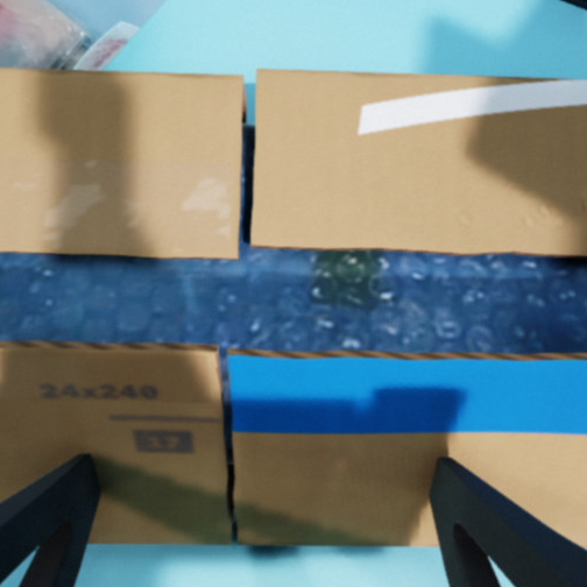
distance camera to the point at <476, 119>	15.5 centimeters
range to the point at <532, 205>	14.9 centimeters
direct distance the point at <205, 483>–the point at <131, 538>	3.5 centimeters
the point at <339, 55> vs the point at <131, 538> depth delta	9.0 centimeters
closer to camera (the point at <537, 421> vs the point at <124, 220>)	The point at <537, 421>
